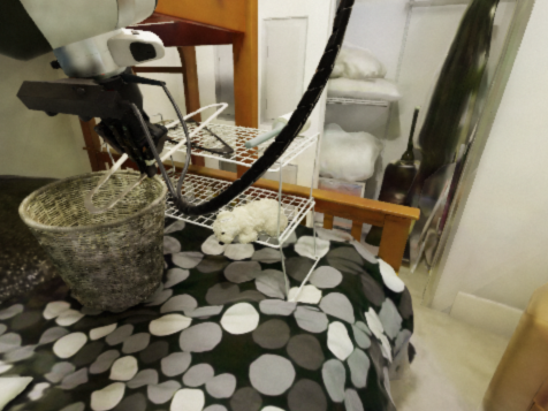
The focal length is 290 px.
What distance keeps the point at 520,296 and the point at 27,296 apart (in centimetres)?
208.7

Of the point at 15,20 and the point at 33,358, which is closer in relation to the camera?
the point at 15,20

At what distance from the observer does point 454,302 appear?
1683mm

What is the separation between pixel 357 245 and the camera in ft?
3.02

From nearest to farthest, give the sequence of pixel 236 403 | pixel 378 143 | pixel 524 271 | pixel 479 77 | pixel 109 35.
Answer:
pixel 109 35 → pixel 236 403 → pixel 524 271 → pixel 479 77 → pixel 378 143

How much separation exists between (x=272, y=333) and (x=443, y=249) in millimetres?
1376

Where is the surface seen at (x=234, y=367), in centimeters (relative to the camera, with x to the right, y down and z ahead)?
(-7.6, 30.9, 54.5)

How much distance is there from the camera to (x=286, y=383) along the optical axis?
0.53m

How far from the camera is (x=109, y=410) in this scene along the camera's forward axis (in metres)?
0.47

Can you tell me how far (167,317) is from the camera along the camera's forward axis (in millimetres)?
649

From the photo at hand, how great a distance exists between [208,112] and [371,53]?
1120 mm

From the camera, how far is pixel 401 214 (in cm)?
86.4

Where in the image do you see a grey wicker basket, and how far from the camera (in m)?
(106, 288), 0.628 m

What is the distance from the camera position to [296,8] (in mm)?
1545

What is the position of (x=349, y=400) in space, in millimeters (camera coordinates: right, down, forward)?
(158, 408, 606)

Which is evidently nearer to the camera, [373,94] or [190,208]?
[190,208]

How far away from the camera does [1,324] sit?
628mm

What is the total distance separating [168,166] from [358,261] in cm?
88.9

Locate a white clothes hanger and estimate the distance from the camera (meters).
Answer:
[122,193], 0.460 meters
